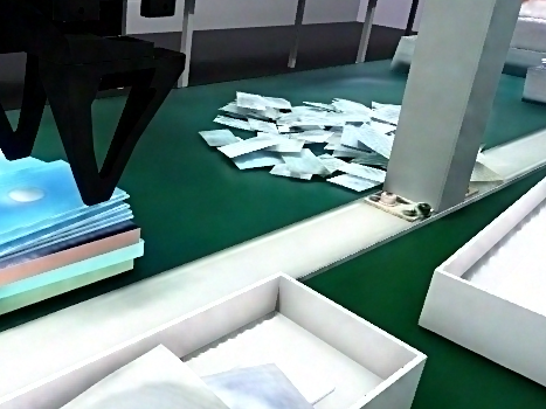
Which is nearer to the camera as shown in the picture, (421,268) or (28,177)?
(28,177)

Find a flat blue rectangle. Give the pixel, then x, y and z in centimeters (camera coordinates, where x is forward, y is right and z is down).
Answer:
(9, 196), at (26.5, -13.0, -0.4)

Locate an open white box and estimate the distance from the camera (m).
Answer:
[517, 295], 0.318 m

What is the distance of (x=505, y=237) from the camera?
38.5 centimetres

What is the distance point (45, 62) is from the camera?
0.684 ft

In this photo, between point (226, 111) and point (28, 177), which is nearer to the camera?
point (28, 177)

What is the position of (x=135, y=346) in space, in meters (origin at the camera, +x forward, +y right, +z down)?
(0.203, -0.050, 0.051)

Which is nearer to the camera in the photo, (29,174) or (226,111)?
(29,174)

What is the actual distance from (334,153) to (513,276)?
0.208 meters

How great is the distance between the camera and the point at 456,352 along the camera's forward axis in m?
0.291

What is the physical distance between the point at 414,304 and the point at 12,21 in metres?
0.242

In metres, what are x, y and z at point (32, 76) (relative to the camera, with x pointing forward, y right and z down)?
(0.297, -0.133, -0.071)

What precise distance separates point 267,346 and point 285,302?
26mm

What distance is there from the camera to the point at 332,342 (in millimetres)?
253

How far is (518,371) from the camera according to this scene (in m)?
0.283

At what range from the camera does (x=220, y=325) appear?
0.240 m

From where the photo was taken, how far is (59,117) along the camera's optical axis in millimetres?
225

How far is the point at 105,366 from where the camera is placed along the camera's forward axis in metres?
0.194

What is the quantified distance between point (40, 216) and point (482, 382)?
0.208 metres
